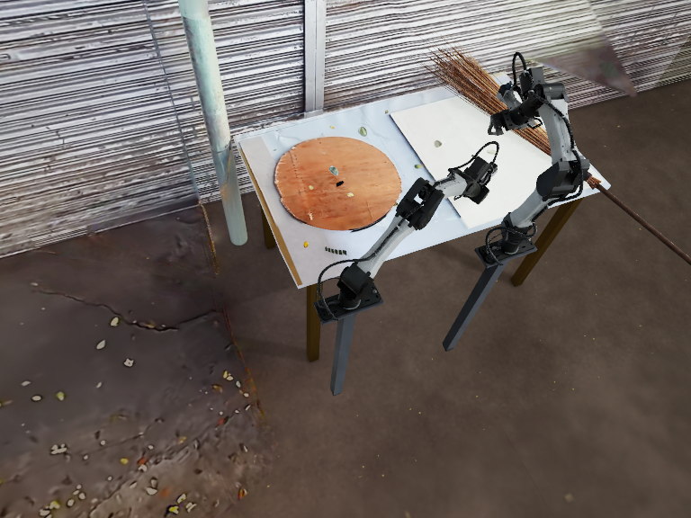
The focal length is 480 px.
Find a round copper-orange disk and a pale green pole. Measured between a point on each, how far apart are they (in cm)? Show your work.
Round copper-orange disk: pixel (379, 181), depth ≈ 183.7 cm
Pale green pole: pixel (217, 139), depth ≈ 190.5 cm
Gap in the image plane ≈ 66.0 cm
Depth gap = 190.5 - 183.7 = 6.8 cm
Straight-line distance = √(gap in the image plane² + depth gap²) = √(66.0² + 6.8²) = 66.3 cm
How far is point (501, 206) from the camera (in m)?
1.802
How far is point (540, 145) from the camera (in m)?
1.955
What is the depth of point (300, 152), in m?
1.894
